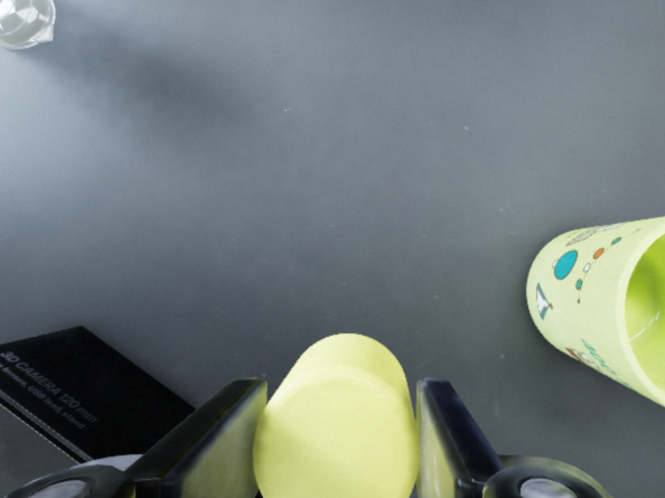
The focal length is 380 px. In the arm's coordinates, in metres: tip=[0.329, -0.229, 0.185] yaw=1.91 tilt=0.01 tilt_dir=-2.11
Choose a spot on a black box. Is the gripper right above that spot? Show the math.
Black box: at (83, 384)
Where the gripper would land: (364, 310)
Error right in the image ≈ -0.148 m
Error up in the image ≈ -0.032 m
Image right, in the arm's axes = (cos(yaw), sin(yaw)) = (cos(1.91), sin(1.91)) = (-0.333, 0.943)
Image up, in the arm's axes = (-sin(yaw), cos(yaw)) = (-0.943, -0.333)
Move = error right * image right + error up * image up = -0.148 * (-0.333, 0.943) + (-0.032) * (-0.943, -0.333) = (0.079, -0.129) m
New position = tip + move = (0.329, -0.229) + (0.079, -0.129) = (0.408, -0.358) m
Distance to move = sqrt(0.079^2 + (-0.129)^2) = 0.151 m
Lined up (within 0.02 m)? 0.151 >= 0.02, so no
